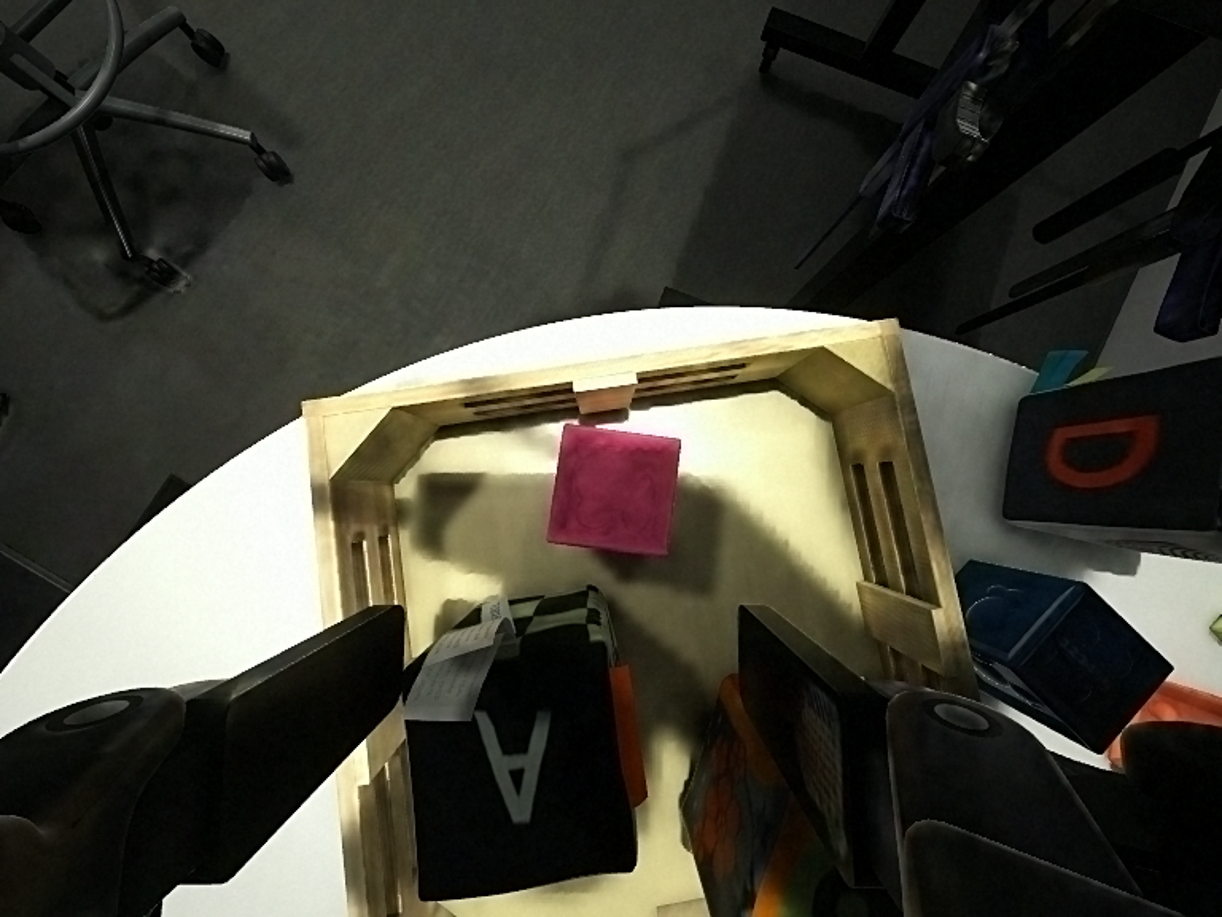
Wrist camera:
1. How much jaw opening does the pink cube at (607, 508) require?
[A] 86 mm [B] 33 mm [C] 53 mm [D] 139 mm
[C]
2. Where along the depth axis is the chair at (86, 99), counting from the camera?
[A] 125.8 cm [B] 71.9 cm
[B]
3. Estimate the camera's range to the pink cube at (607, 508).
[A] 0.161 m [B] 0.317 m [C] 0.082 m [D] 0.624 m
[A]
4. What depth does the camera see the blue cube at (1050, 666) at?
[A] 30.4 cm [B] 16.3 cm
[B]
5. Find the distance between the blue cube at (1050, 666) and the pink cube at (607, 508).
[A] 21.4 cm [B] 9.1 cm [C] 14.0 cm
[A]
